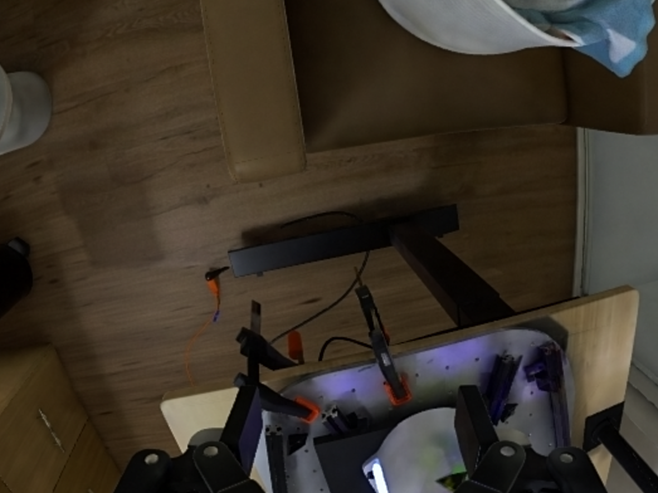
**Based on the wrist camera, what up or down move of the end effector aligns it with pixel [248, 174] (mm)? Write numbers in words.**
Up fifty millimetres

**For alignment with pixel [248, 174], would you move the gripper left or right?**
Left

**Tell me whether the jaws would still fall short of pixel [248, 174] once pushed 570 millimetres along their axis. (yes/no)**
No

